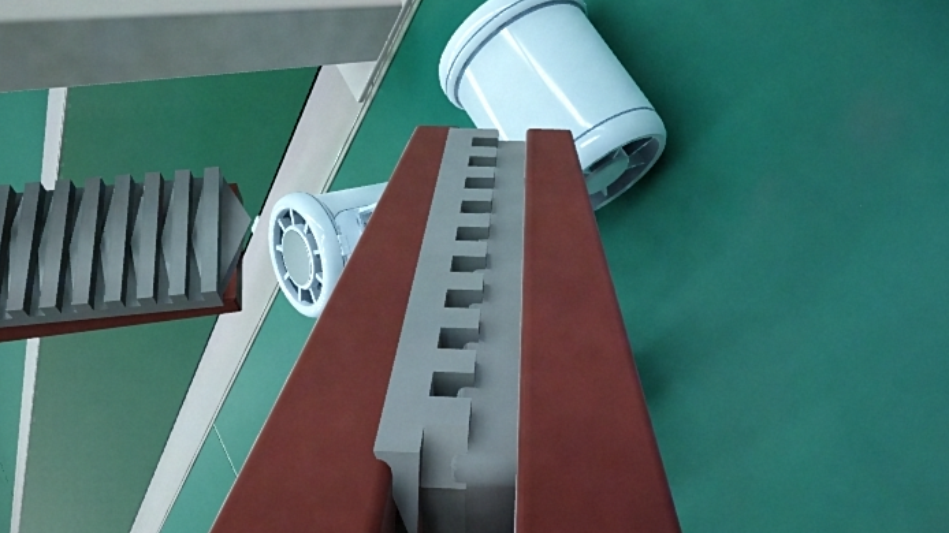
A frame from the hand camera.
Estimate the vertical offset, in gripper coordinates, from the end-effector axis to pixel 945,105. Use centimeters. Down by 4.0 centimetres
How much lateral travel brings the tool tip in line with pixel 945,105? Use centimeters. Right by 11.0 centimetres
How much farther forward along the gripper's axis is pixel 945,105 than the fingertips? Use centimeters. 15.7 centimetres
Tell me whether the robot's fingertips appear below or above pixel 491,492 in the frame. Above
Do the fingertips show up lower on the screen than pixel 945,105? Yes
